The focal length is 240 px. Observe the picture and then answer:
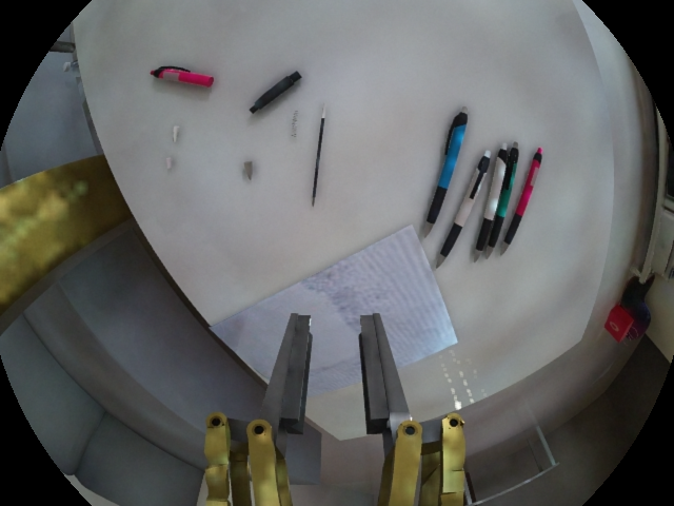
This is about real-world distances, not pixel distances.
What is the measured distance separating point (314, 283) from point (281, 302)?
0.159 ft

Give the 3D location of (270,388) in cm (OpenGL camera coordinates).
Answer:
(-3.0, -6.1, -9.4)

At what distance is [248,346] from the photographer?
31.4cm

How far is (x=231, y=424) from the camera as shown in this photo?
75 millimetres

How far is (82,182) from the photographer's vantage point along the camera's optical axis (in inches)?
9.52

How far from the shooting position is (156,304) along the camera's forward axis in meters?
0.541

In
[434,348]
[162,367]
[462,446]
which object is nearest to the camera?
[462,446]

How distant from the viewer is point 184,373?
0.535m

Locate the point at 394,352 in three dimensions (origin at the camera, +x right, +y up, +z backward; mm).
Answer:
(82, -142, -319)

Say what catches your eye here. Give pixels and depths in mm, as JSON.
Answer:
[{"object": "green pen", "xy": [513, 160], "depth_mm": 190}, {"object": "white pen", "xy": [449, 245], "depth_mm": 235}, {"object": "blue pen", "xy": [453, 148], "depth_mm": 191}, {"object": "pink-red pen", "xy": [532, 178], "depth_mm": 199}]

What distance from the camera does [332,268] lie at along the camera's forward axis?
0.840ft

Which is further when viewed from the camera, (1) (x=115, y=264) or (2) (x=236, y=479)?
(1) (x=115, y=264)

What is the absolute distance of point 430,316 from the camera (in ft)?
0.950

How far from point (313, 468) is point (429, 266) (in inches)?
45.92

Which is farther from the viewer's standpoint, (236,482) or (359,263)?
(359,263)

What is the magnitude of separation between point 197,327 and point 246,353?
47.4 centimetres

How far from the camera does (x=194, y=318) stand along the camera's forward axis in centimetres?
66.7

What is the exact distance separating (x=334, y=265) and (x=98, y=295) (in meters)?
0.575
